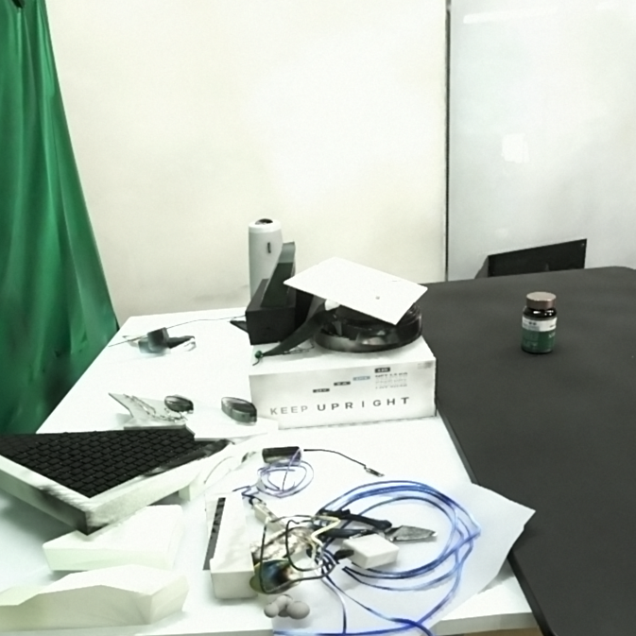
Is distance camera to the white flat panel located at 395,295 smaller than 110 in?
Yes.

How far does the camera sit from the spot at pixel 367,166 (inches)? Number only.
94.9

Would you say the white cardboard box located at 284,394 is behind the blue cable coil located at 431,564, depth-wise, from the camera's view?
Yes.

